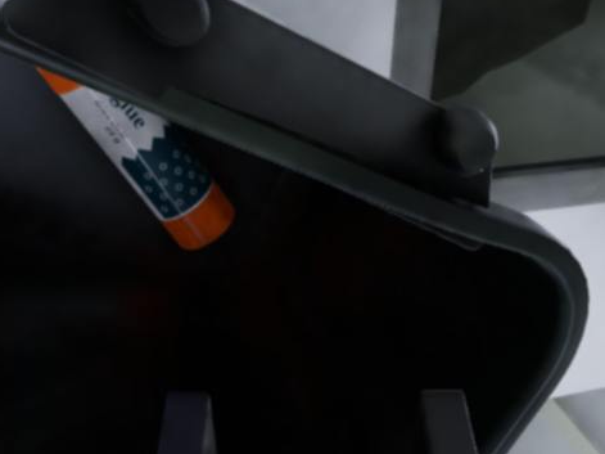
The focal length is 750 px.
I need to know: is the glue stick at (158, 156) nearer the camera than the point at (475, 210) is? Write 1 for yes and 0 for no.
0

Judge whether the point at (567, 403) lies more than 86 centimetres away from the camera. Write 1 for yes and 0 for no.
1

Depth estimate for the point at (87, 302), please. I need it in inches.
Around 10.8 inches.

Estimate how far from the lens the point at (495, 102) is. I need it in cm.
Around 70.1 centimetres.

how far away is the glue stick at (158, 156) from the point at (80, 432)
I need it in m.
Around 0.106 metres.

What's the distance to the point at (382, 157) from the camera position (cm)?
Around 15.1 centimetres.

